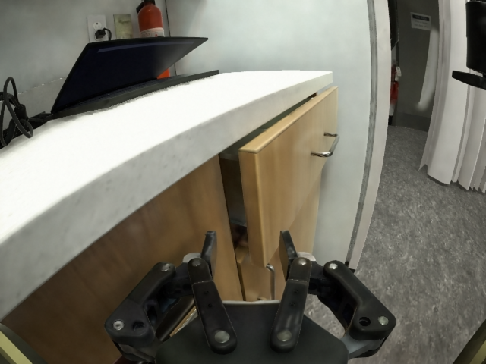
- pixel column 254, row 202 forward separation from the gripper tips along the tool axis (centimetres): 4.4
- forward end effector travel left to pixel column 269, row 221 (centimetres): 6.3
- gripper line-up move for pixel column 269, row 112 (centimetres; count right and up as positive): [2.4, 9.2]
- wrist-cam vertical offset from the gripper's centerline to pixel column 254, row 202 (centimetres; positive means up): 1.1
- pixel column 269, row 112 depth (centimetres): 23.3
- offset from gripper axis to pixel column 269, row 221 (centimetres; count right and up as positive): [2.5, -2.0]
